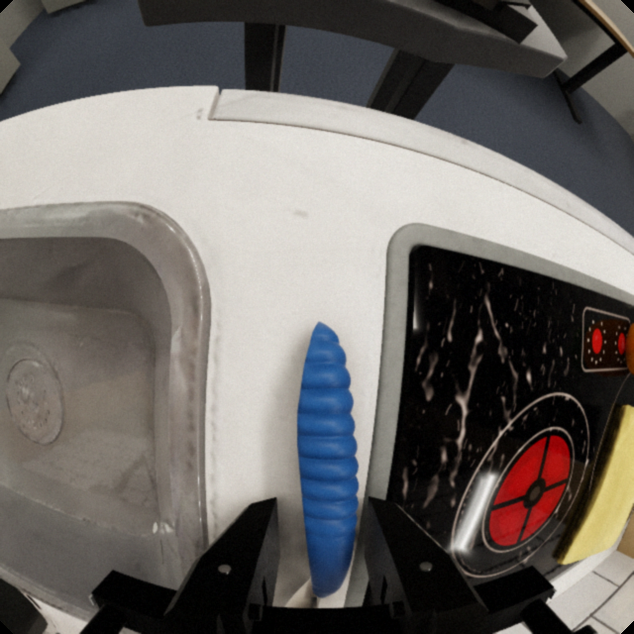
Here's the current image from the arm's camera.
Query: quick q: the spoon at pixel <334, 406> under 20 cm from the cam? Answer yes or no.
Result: Yes.
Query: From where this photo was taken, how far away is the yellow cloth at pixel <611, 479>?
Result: 10.1 cm.
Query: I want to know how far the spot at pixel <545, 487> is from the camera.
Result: 9.7 cm.
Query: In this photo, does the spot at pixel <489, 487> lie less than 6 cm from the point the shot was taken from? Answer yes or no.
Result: No.
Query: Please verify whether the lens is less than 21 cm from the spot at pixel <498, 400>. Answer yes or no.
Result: Yes.
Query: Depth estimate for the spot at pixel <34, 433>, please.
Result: 11.0 cm.
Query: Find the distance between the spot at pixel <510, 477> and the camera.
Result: 9.3 cm.
